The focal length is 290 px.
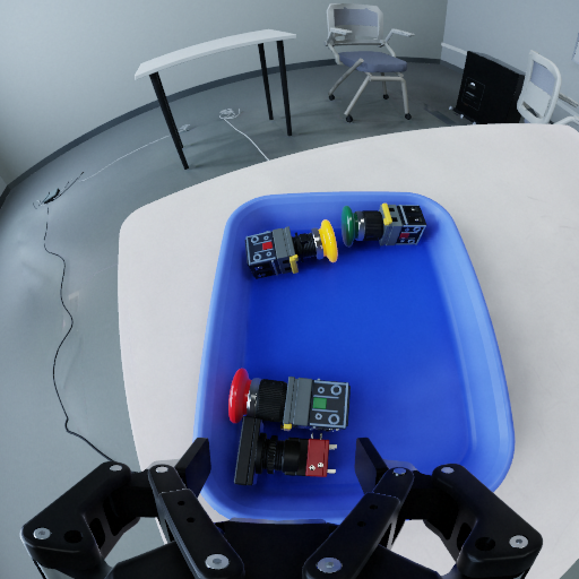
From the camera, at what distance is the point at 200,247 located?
29.6 cm

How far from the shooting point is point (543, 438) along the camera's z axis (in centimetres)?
15.6

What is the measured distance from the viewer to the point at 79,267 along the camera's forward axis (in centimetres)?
133.7

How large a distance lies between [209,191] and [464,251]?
0.301 m

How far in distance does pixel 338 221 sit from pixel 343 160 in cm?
13.2

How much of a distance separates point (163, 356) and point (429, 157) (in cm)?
42.3

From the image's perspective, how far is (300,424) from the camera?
16.6 centimetres

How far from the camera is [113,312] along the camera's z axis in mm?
1153

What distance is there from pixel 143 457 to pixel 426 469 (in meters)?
0.220

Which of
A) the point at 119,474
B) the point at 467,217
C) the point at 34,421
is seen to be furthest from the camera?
the point at 34,421

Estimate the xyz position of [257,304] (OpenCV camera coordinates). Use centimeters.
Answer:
(-2.8, 1.3, 24.9)

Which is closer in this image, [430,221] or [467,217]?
[430,221]

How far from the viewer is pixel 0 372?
1009 millimetres

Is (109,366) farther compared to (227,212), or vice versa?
(109,366)

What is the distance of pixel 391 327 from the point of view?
22.6 cm

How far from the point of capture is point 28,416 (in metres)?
0.884

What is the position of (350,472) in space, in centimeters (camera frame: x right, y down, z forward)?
(4.2, 12.8, 17.0)
